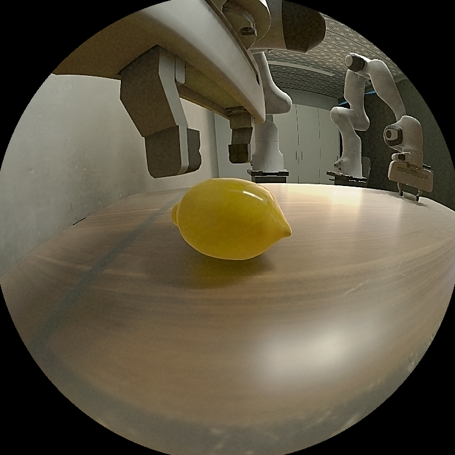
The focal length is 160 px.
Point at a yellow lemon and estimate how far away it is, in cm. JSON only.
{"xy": [230, 207], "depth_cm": 8.5}
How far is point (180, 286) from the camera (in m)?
0.094
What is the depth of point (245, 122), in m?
0.125
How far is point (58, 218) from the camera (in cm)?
20.0
